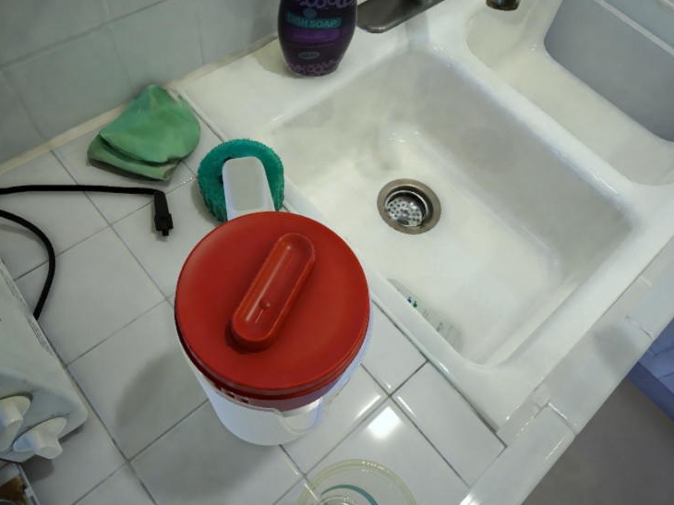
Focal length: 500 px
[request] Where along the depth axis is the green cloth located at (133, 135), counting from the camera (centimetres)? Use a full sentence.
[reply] Measured from the camera, the green cloth located at (133, 135) is 58.0 centimetres away.
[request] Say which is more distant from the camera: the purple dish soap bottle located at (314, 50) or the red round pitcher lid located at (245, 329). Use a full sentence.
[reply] Ranking the purple dish soap bottle located at (314, 50) and the red round pitcher lid located at (245, 329) by depth, the farther comes out as the purple dish soap bottle.
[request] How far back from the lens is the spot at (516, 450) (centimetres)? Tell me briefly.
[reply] The scene depth at the spot at (516, 450) is 49.8 centimetres.
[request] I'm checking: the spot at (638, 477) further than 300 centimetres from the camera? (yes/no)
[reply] No
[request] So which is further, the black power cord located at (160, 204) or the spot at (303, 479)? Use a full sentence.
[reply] Comparing the spot at (303, 479) and the black power cord located at (160, 204), the more distant object is the black power cord located at (160, 204).
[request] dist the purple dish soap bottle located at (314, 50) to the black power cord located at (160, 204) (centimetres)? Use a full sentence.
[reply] The Euclidean distance from the purple dish soap bottle located at (314, 50) to the black power cord located at (160, 204) measures 28.1 centimetres.
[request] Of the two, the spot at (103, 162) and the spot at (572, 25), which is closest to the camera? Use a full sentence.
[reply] Of the spot at (103, 162) and the spot at (572, 25), the one in front from the camera's view is the spot at (103, 162).
